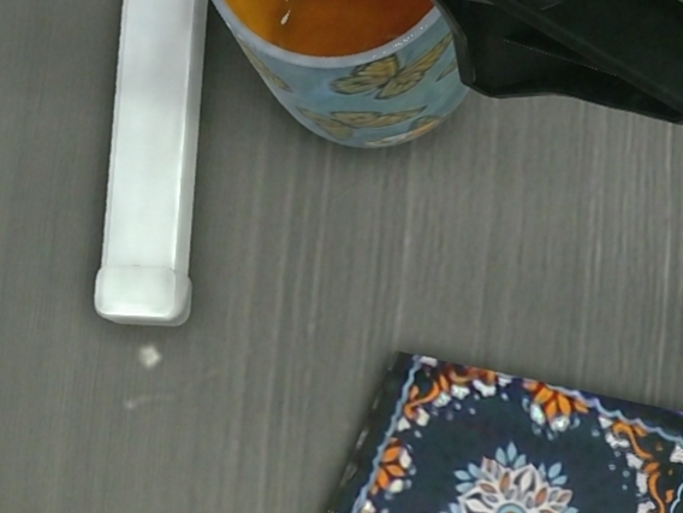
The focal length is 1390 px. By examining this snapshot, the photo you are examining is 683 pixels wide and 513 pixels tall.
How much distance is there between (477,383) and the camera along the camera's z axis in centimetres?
51.1

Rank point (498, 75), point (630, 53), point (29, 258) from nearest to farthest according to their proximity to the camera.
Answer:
1. point (630, 53)
2. point (498, 75)
3. point (29, 258)

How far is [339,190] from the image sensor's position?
536mm

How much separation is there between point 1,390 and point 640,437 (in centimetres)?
24.3

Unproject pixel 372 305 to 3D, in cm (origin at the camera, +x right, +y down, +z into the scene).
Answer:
(1.2, 1.8, 52.7)

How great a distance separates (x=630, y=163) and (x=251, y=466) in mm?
181

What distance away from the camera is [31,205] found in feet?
1.809

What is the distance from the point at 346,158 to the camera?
1.763 feet

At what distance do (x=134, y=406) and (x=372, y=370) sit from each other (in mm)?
93

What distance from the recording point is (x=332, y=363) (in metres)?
0.525

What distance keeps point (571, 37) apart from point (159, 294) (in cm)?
26.3

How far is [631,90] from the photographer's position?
1.051ft

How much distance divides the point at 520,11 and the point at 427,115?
0.748 ft

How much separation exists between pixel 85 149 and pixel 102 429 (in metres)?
0.111

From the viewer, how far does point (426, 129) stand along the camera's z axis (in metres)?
0.522

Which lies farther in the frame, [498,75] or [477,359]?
[477,359]

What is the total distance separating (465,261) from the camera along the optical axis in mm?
525

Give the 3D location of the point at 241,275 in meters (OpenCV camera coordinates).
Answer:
(-0.039, 0.007, 0.535)

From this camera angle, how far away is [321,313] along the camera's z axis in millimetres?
529

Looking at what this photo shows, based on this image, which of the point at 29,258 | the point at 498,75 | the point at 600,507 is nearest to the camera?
the point at 498,75

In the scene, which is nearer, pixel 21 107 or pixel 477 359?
pixel 477 359

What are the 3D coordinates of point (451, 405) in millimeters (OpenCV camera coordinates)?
(40, 54, 511)
